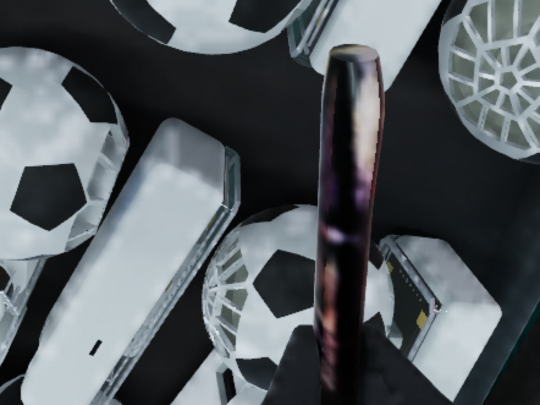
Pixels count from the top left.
**Question:** Estimate the distance from the fingertips to the soccer ball gadget located at column 42, row 125. (Unit: centimeters)
**Answer:** 10.8

